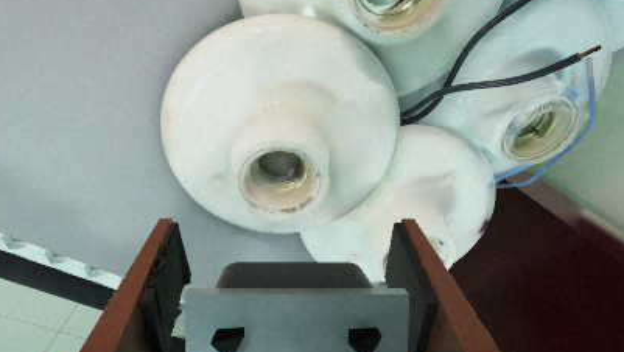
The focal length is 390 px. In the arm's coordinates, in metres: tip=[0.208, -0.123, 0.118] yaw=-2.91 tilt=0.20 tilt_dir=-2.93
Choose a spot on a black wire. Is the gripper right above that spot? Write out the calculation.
Black wire: pixel (462, 58)
Where the gripper would land: (257, 158)
Gap right in the picture: about 0.112 m
Gap up in the picture: about 0.044 m
Picture right, in the arm's axes = (cos(yaw), sin(yaw)) = (cos(-2.91), sin(-2.91)) = (-0.973, -0.230)
Picture up, in the arm's axes = (-sin(yaw), cos(yaw)) = (0.230, -0.973)
Move = gap right * picture right + gap up * picture up = 0.112 * (-0.973, -0.230) + 0.044 * (0.230, -0.973) = (-0.099, -0.069) m
Target = tip + move = (0.208, -0.123) + (-0.099, -0.069) = (0.109, -0.192) m
Distance to move = sqrt((-0.099)^2 + (-0.069)^2) = 0.121 m
Lined up (within 0.02 m)? 0.121 >= 0.02, so no
